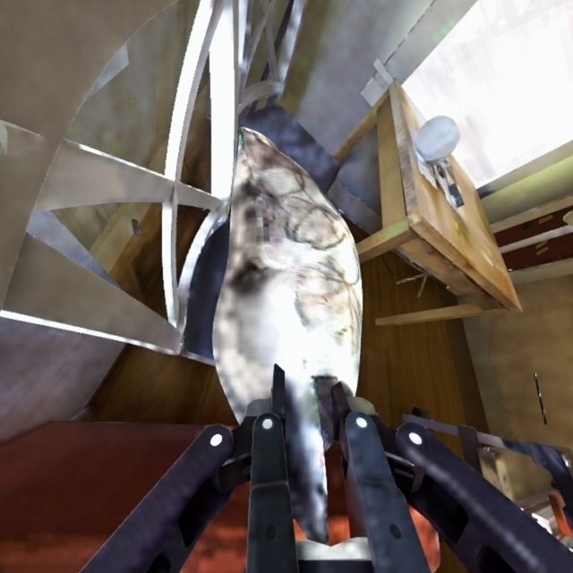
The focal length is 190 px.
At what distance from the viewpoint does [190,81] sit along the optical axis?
18.5 centimetres

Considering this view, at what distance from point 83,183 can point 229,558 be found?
329 millimetres

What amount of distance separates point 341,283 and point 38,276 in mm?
159

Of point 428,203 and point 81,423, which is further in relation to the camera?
point 428,203

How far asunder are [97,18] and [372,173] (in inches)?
62.50

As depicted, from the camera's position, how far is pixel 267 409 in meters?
0.088

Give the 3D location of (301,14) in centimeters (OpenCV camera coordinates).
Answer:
(4.6, -84.3, 58.1)

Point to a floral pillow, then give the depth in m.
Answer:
(269,315), 0.136 m

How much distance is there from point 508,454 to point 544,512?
71 millimetres

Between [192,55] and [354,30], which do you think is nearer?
[192,55]

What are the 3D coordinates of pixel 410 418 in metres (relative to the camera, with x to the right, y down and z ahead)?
(0.322, 0.343, 0.487)

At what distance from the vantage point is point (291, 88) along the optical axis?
994 mm

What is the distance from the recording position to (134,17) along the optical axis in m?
0.100

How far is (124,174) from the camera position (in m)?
0.125

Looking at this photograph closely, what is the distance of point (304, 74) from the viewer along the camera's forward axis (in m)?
0.943

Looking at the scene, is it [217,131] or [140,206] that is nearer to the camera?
[217,131]

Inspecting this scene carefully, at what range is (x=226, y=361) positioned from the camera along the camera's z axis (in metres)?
0.144

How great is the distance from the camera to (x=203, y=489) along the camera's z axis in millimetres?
74
